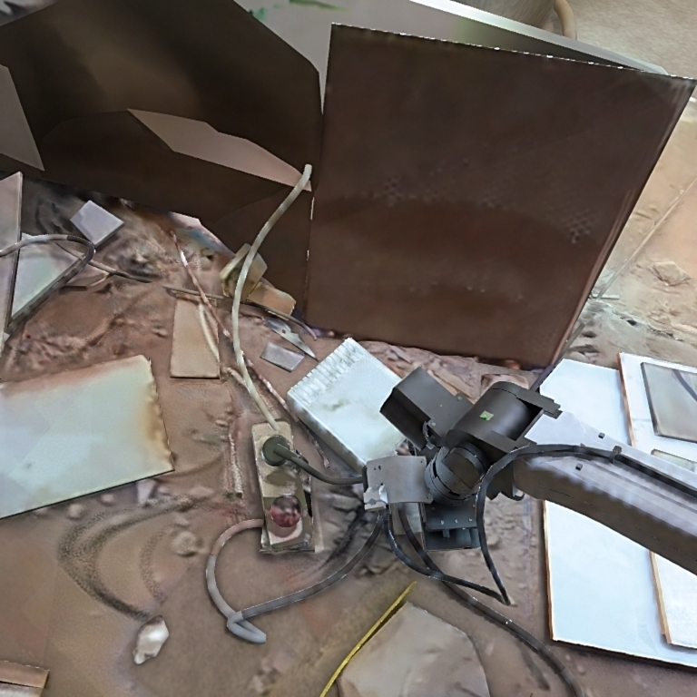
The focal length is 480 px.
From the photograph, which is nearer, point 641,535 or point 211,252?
point 641,535

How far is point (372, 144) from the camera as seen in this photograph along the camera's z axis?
0.588m

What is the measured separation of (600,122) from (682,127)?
1.220 meters

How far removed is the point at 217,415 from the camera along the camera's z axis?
677 mm

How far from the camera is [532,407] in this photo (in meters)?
0.395

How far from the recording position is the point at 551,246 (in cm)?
64.5

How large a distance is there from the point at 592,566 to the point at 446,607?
19.6cm

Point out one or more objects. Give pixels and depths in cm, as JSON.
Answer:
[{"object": "dark brown square sheet", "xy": [469, 252], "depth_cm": 65.8}, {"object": "white rectangular panel", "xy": [637, 406], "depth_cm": 71.8}, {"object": "power socket strip", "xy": [277, 487], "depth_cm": 59.2}]

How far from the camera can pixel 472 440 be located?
38.8 centimetres

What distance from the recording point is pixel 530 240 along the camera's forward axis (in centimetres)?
64.2

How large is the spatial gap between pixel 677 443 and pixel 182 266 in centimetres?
79.9

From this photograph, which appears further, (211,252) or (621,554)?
(211,252)

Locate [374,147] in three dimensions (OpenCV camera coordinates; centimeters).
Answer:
(3.2, -24.8, 58.9)

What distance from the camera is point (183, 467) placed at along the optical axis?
63.2cm

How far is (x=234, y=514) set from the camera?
0.609 m

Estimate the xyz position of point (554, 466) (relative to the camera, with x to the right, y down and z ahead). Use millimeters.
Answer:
(149, 85, 347)

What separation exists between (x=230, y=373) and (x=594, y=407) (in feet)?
1.812

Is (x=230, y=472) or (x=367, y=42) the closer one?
(x=367, y=42)
